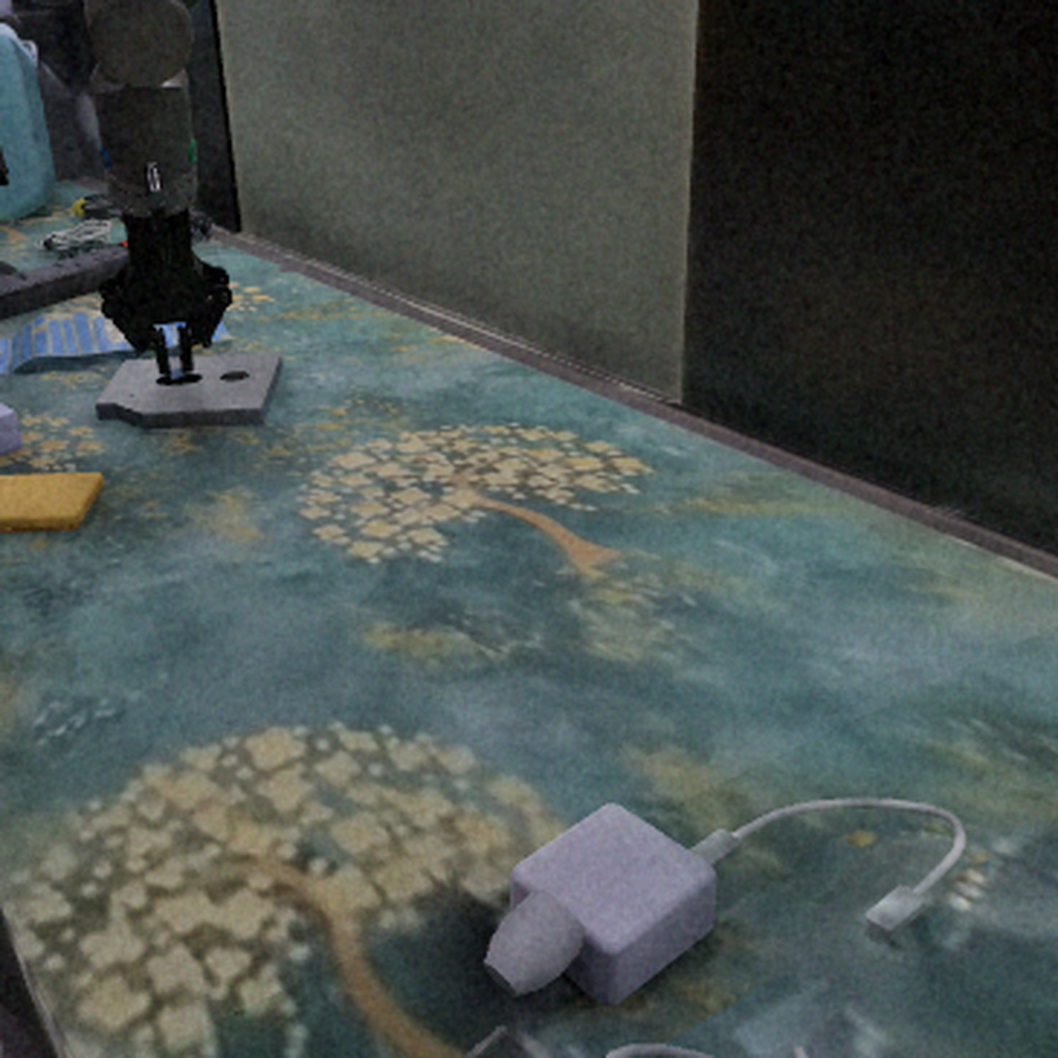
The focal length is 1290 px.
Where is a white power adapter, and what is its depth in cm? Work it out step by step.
Location: (569, 923)
Endpoints: (542, 846), (647, 979)
Apparent span = √((647 − 542)² + (979 − 846)²) = 169 px
Real span ≈ 5.7 cm
Depth = focal length × real span ÷ apparent span = 1290 × 5.7 ÷ 169 = 43.5 cm
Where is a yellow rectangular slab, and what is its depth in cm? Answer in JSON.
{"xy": [21, 505], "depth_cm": 79.4}
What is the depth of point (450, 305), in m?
1.141
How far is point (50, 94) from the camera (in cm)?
177.4
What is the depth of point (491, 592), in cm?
68.3
